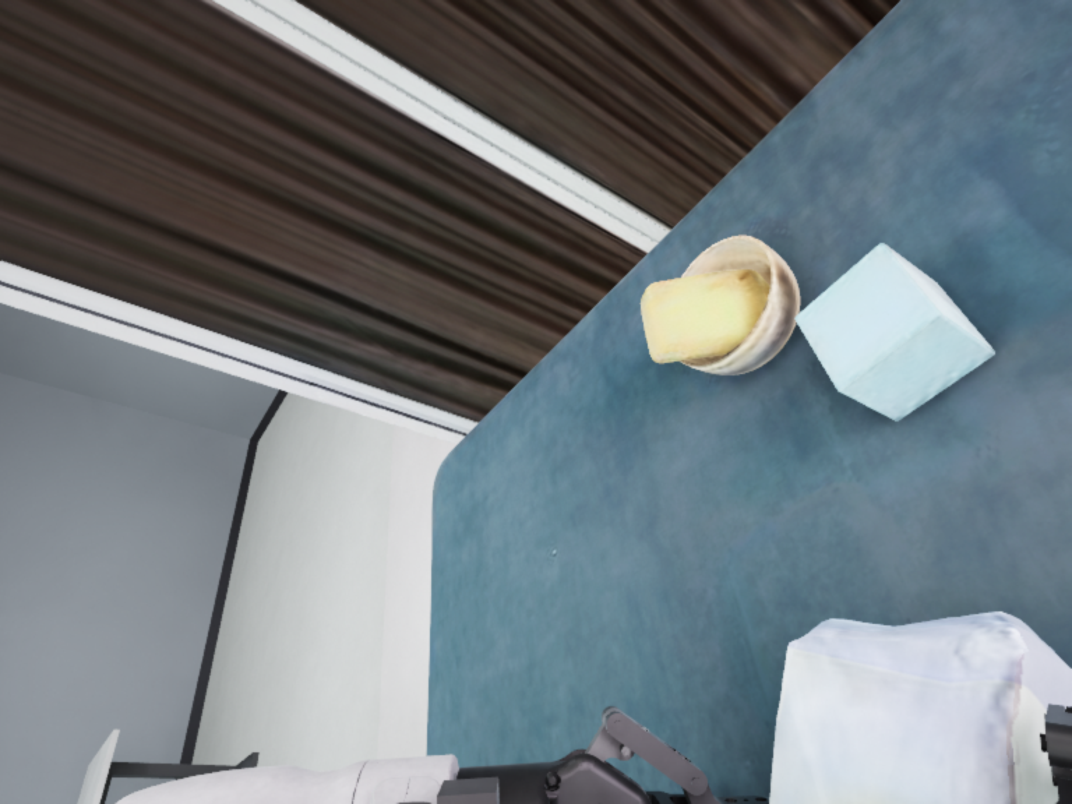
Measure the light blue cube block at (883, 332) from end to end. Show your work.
True span: about 9.5 cm
Opposite edges: (838, 279), (936, 394)
Span in pixels = sqrt((936 - 838)^2 + (394 - 279)^2) = 151 px
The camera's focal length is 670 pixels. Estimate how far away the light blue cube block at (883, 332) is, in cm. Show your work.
Depth = focal length * true span / span in pixels = 670 * 9.5 / 151 = 42.2 cm
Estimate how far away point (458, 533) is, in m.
0.92
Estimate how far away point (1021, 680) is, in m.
0.26
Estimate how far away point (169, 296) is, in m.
1.08
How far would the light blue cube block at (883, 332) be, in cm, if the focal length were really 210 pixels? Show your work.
Depth = focal length * true span / span in pixels = 210 * 9.5 / 151 = 13.2 cm
